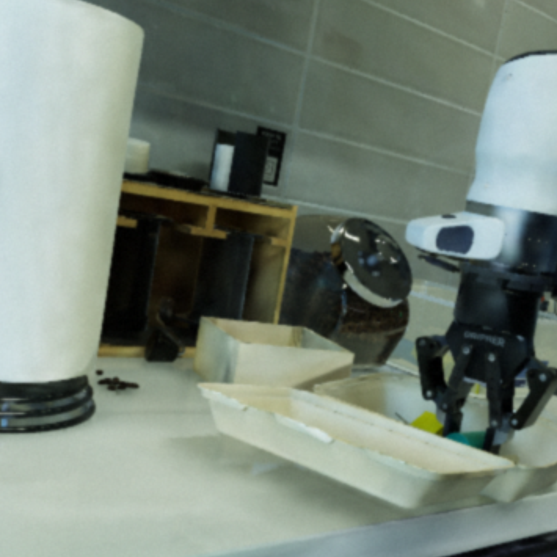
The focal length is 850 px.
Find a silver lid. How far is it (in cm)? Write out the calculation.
Location: (367, 247)
Edges: (336, 227), (406, 297)
Apparent span = √((406 − 336)² + (297 − 227)²) = 99 px
Real span ≈ 12.7 cm
Distance from the camera = focal length × real span / apparent span = 850 × 12.7 / 99 = 109.0 cm
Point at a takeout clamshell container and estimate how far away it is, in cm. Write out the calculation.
Location: (380, 443)
Edges: (226, 384), (548, 486)
Apparent span = √((548 − 226)² + (486 − 384)²) = 338 px
Real span ≈ 28.5 cm
Distance from the camera = focal length × real span / apparent span = 850 × 28.5 / 338 = 71.7 cm
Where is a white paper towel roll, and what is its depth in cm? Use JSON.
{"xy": [50, 276], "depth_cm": 62.9}
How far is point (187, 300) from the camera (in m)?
1.122
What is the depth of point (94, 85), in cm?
62.1
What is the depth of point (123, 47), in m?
0.634
